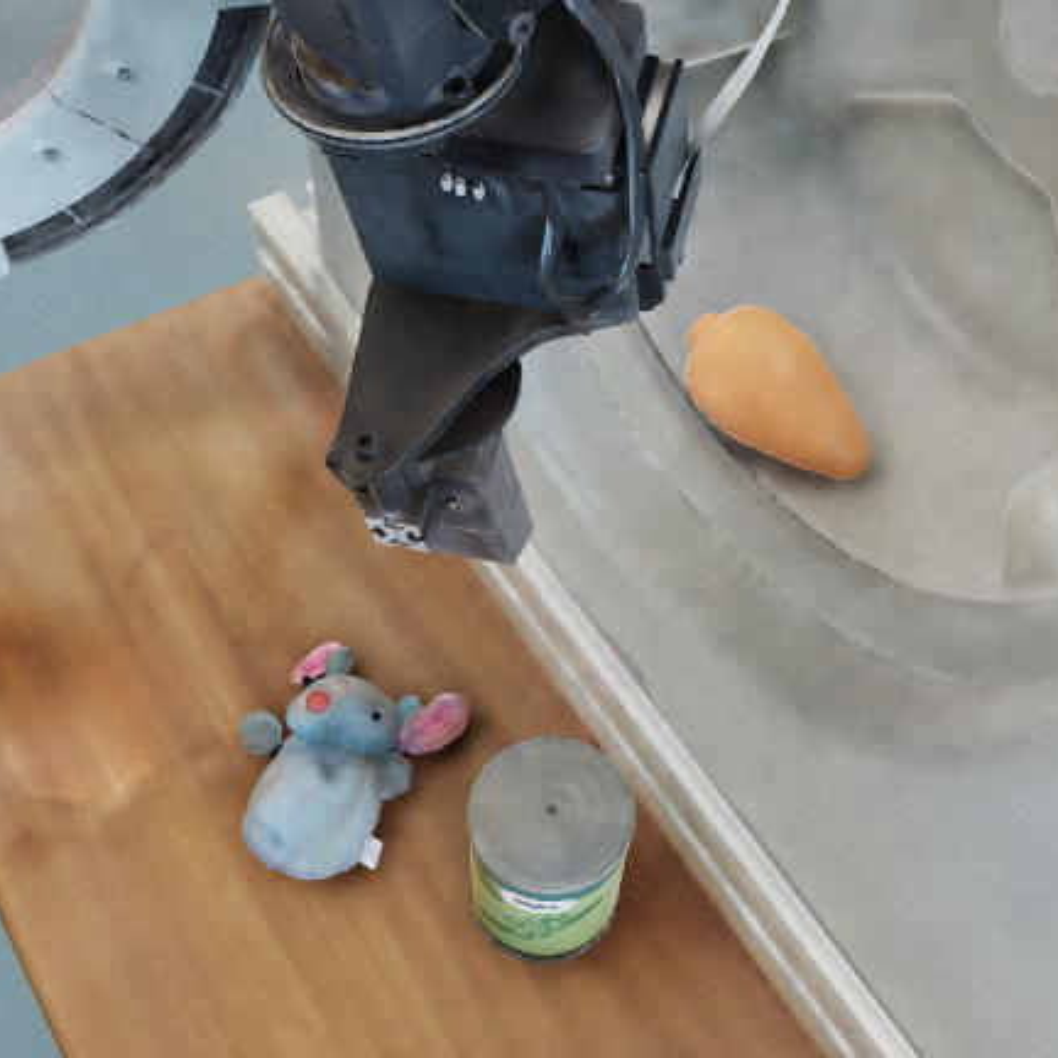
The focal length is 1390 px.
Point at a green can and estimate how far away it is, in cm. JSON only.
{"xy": [557, 799], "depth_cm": 36.1}
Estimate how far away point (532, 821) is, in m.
0.357
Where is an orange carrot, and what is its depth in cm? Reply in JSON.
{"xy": [723, 378], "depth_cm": 35.6}
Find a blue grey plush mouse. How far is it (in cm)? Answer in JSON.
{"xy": [307, 809], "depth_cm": 39.1}
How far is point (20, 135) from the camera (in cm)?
35.5
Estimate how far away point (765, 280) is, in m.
0.400
